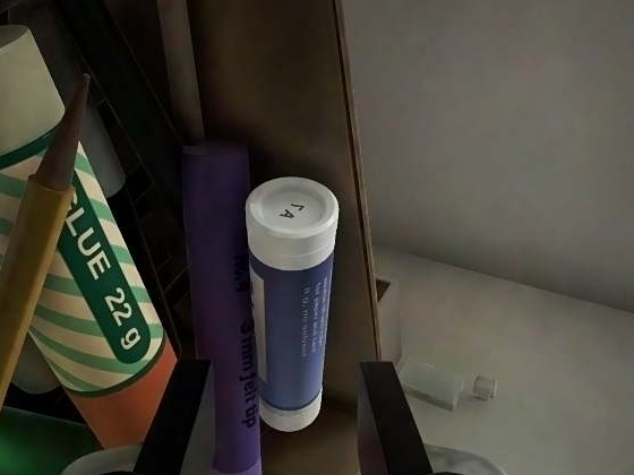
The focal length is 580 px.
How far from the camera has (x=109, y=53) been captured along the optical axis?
12.2 cm

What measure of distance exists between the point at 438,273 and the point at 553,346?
0.426m

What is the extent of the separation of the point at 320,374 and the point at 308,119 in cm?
8.4

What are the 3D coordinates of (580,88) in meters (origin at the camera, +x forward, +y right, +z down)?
(1.377, 0.615, -0.349)

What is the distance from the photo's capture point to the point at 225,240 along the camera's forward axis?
0.149 meters

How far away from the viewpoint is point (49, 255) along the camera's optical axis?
0.320 ft

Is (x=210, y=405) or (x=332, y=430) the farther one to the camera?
(x=332, y=430)

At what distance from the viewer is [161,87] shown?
16.0 cm

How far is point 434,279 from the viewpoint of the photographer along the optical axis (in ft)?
6.355

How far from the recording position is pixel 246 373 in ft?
0.545

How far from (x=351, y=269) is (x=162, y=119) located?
0.225 ft

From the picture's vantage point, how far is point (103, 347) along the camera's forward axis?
12.1 centimetres

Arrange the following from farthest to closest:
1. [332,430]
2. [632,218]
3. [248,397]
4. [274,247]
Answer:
1. [632,218]
2. [332,430]
3. [248,397]
4. [274,247]

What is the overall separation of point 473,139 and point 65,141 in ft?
5.284

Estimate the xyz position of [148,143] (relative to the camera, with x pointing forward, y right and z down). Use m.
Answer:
(0.137, -0.041, -0.023)

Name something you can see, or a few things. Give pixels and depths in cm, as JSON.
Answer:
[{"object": "blue glue stick", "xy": [292, 371], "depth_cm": 16.9}]

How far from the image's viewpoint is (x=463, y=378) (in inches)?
62.69
